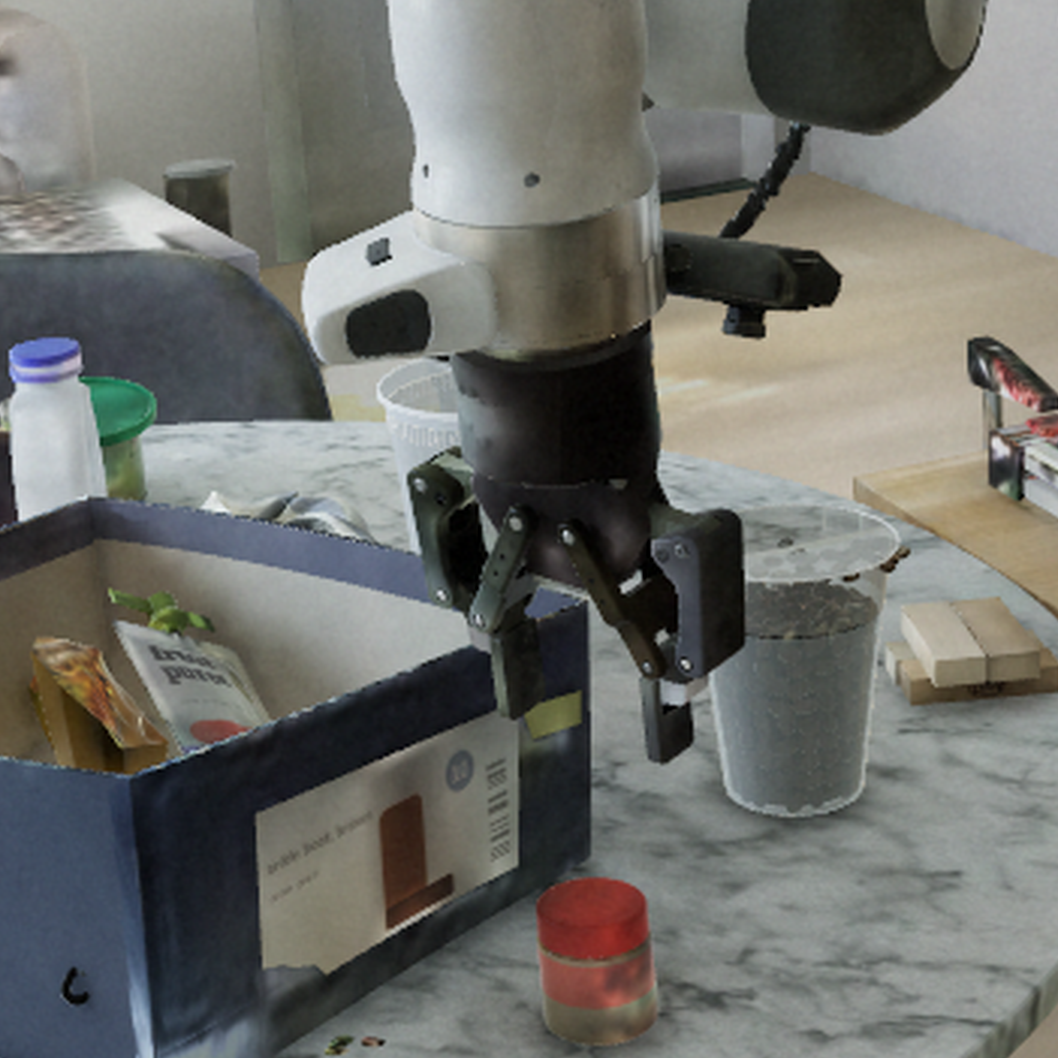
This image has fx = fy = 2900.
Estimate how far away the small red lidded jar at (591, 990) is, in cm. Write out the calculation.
Real size ≈ 4.4 cm
Opposite edges: (543, 994), (656, 985)
Size in pixels = √((656 - 543)² + (994 - 985)²) = 113 px
Depth = focal length · real size / size in pixels = 2900 · 4.4 / 113 = 112.9 cm
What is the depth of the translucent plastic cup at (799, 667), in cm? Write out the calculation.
Real size ≈ 14.3 cm
Opposite edges: (775, 813), (827, 506)
Size in pixels = √((827 - 775)² + (813 - 506)²) = 311 px
Depth = focal length · real size / size in pixels = 2900 · 14.3 / 311 = 133.3 cm
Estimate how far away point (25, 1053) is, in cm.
113.6
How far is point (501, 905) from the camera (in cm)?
123.4
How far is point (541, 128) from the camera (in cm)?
97.2
